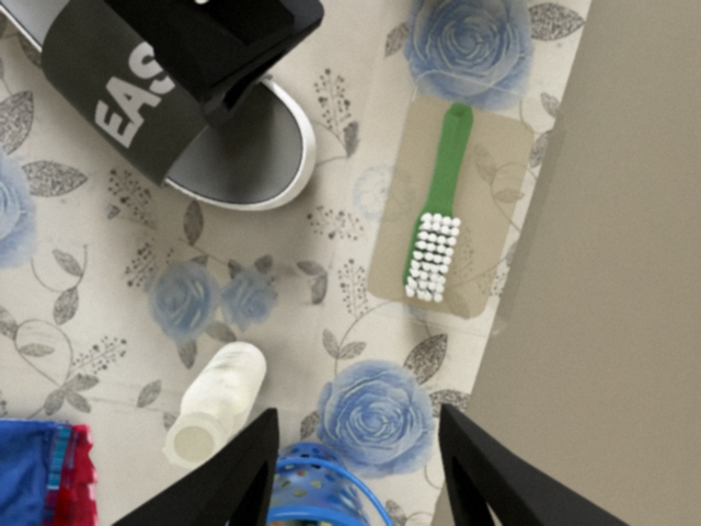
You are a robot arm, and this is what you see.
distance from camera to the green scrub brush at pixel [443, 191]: 268mm
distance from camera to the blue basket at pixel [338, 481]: 251mm
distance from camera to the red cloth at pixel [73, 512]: 296mm
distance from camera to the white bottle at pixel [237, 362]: 247mm
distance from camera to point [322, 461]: 251mm
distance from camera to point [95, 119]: 199mm
